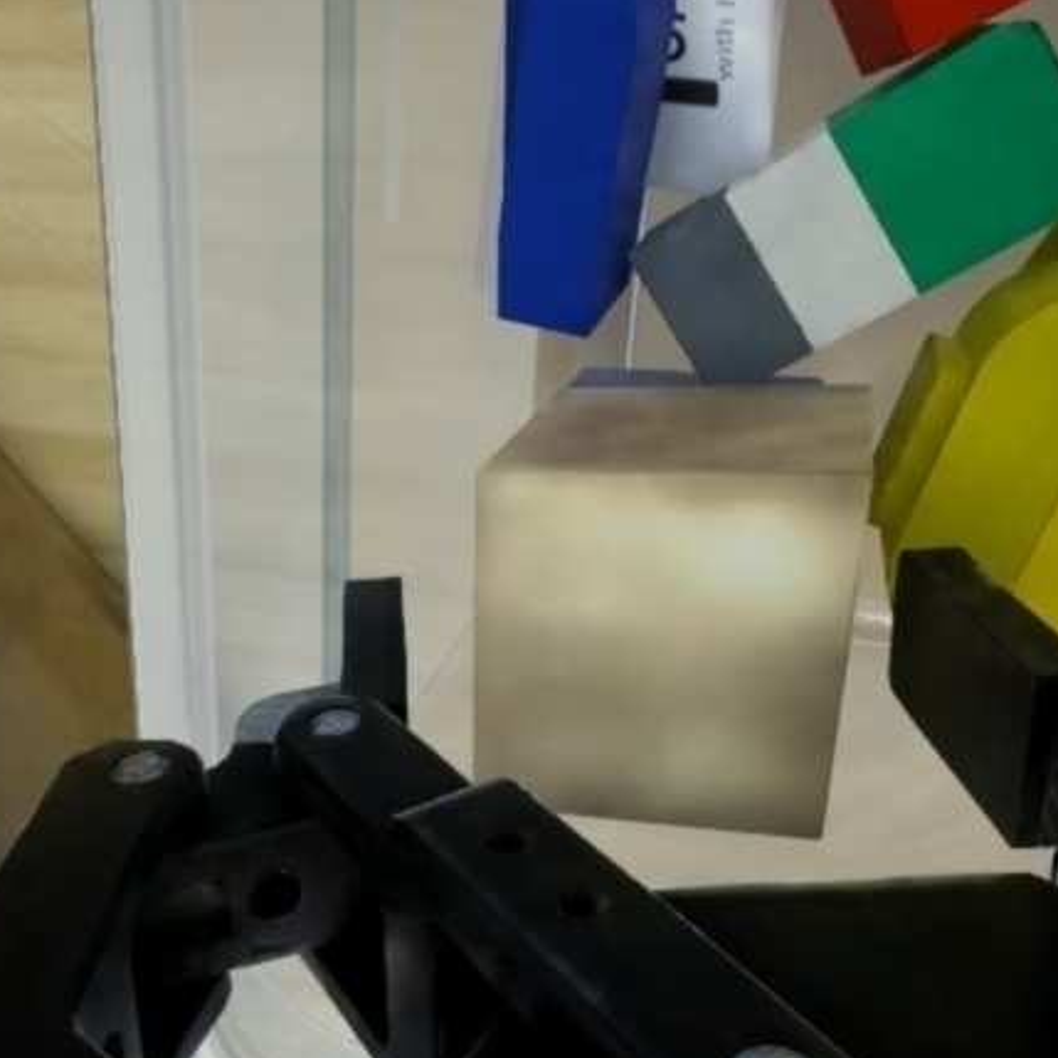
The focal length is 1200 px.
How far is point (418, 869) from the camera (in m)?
0.090
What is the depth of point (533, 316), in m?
0.221
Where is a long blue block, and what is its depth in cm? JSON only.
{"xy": [575, 38], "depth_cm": 19.5}
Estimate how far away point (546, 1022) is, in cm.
7.7
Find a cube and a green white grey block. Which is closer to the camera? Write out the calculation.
Cube: at (672, 701), depth: about 16.9 cm
Green white grey block: at (958, 198), depth: about 19.7 cm
Comparison: 16.9 < 19.7
Answer: cube
